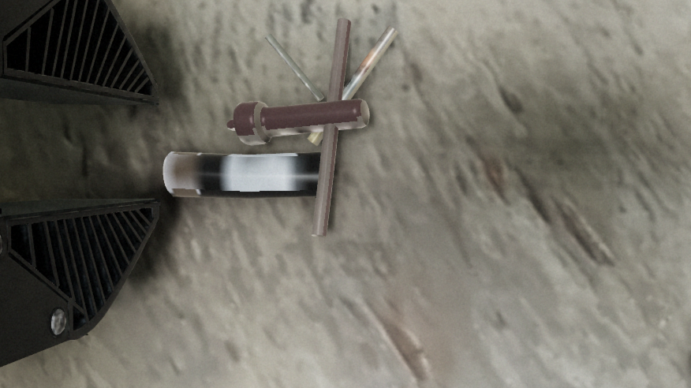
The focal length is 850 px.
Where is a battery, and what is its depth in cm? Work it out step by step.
Position in the image: (201, 167)
Opposite edges: (242, 154), (242, 198)
Size in the image = 198 - 154 = 44 px
Actual size ≈ 1.1 cm
Distance = focal length × actual size / size in the image = 850 × 1.1 / 44 = 21.3 cm
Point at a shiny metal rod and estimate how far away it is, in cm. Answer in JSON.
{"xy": [362, 72], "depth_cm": 20.9}
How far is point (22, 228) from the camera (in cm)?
14.2
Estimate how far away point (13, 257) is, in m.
0.139
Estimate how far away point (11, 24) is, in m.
0.137
